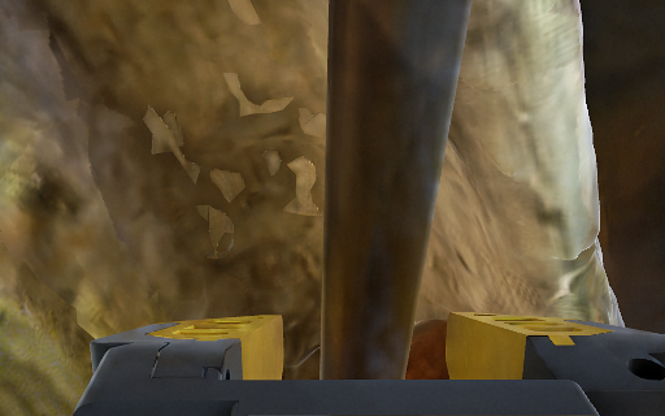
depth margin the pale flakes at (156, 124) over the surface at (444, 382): 12cm.
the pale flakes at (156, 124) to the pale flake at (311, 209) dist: 6cm.
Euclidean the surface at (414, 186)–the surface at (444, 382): 5cm.
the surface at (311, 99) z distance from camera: 21cm.
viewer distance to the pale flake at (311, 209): 23cm.
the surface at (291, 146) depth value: 22cm.
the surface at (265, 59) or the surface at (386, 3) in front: The surface at (386, 3).
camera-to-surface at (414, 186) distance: 13cm.
